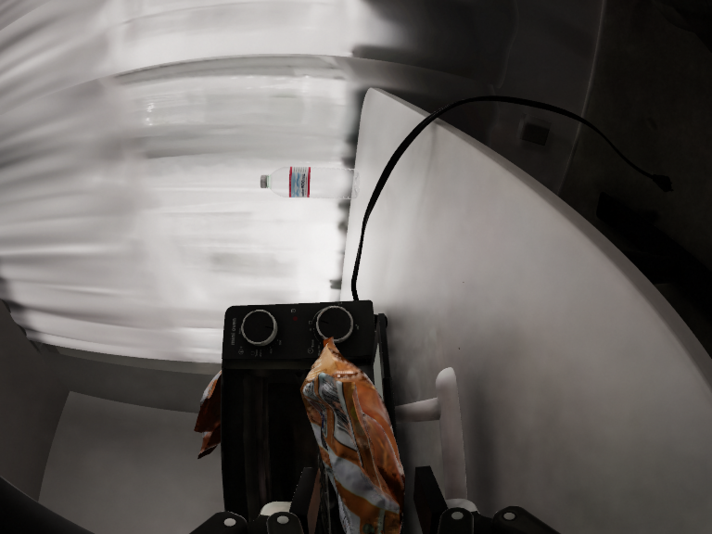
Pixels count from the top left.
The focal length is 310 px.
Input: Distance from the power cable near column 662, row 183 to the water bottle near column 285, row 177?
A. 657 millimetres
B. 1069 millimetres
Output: A
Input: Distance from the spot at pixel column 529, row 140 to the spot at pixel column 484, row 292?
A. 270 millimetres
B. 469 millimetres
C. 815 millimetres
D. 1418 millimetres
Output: C
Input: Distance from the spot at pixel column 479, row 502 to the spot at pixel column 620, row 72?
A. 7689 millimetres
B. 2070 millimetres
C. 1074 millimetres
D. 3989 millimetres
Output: C
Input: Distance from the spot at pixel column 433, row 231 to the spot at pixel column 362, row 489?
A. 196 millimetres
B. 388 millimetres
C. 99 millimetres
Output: A
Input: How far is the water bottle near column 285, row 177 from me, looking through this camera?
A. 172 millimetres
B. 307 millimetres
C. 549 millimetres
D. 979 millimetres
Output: C
